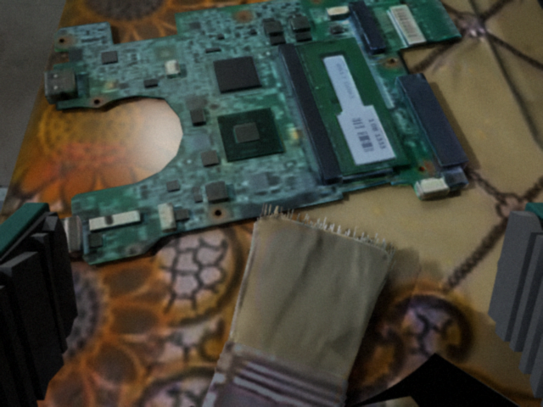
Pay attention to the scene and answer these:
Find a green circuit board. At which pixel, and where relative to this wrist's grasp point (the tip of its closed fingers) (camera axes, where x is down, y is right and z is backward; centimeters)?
(232,96), offset (-5.6, -1.9, -11.7)

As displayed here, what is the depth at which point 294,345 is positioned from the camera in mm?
151

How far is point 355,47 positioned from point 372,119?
0.133 feet

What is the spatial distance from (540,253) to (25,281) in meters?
0.079

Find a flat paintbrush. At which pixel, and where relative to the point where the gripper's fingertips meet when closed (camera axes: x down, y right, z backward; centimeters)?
(293, 306), offset (2.0, 0.4, -6.0)

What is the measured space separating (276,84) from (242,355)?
118 millimetres

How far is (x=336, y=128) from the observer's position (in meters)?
0.202

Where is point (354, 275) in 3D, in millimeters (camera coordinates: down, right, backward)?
(23, 26, -162)

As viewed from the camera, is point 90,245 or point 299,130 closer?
point 90,245

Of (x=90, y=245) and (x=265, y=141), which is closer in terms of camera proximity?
(x=90, y=245)

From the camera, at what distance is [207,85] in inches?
8.50

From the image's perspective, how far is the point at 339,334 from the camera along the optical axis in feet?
0.502

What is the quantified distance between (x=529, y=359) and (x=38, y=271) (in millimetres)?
81

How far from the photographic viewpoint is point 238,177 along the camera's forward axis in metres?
0.193

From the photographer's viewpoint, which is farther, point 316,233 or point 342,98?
point 342,98

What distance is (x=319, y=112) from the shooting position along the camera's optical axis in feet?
0.675

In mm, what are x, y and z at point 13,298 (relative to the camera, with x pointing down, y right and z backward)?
(14, -37, -73)

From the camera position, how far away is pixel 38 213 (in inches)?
3.47

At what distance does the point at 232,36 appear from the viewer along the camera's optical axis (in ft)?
0.758
